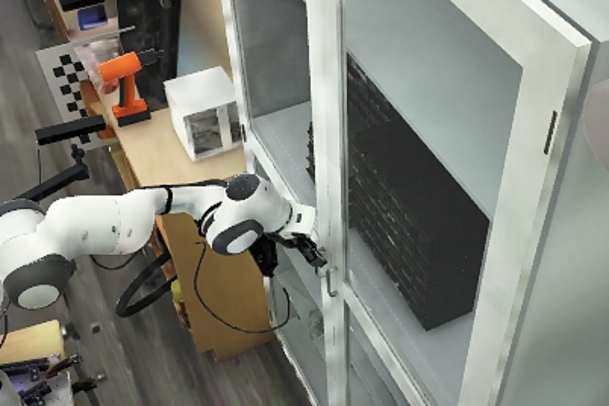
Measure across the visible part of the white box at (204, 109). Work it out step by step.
True span ≈ 26.0 cm
Opposite edges: (194, 73), (217, 154)
Span in the image = √((217 - 194)² + (154 - 73)²) = 84 px
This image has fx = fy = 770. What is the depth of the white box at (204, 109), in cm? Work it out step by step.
Depth = focal length × true span / span in the image = 770 × 26.0 / 84 = 238.3 cm
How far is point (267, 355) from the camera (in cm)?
305.3
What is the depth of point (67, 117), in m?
2.97
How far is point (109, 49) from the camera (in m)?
2.79
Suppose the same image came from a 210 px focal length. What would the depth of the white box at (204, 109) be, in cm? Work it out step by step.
Depth = focal length × true span / span in the image = 210 × 26.0 / 84 = 65.0 cm
